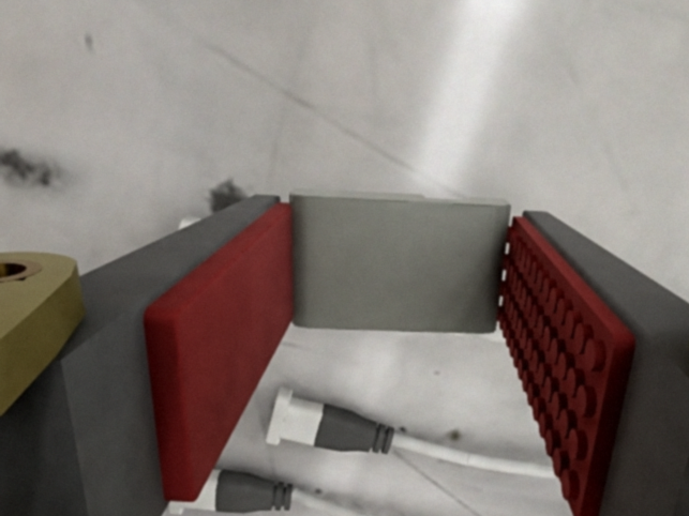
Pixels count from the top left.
Query: where's the white cable seen at (316,427) from the tool tip, lateral vertical and depth
Result: 27 millimeters to the left, 67 millimeters down and 50 millimeters forward
